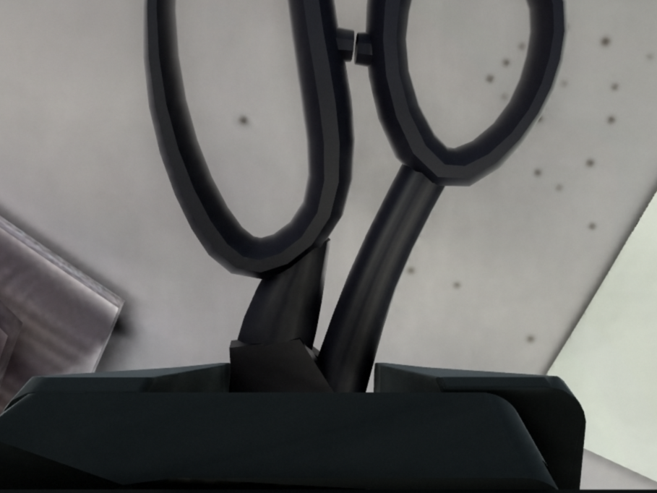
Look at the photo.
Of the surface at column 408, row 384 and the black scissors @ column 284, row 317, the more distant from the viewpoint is the black scissors @ column 284, row 317.
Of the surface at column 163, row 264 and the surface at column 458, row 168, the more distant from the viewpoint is the surface at column 163, row 264.
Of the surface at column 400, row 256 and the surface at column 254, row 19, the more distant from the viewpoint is the surface at column 254, row 19.
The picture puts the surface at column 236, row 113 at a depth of 0.221 m.
